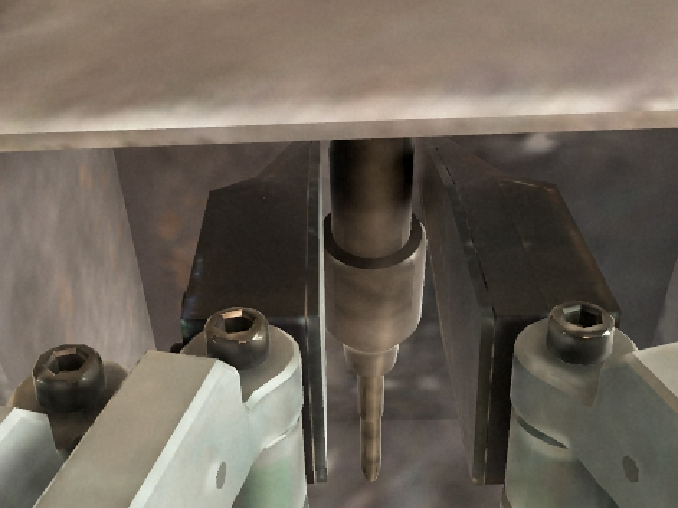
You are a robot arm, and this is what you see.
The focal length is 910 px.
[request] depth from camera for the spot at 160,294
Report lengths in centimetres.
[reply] ~18.4 cm
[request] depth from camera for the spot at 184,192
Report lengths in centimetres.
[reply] ~16.6 cm
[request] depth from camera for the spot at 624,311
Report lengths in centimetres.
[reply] ~19.0 cm
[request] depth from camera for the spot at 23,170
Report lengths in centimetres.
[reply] ~11.6 cm
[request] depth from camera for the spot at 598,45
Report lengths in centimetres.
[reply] ~9.5 cm
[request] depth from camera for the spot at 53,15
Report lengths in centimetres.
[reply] ~10.4 cm
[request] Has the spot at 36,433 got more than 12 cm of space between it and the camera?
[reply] nope
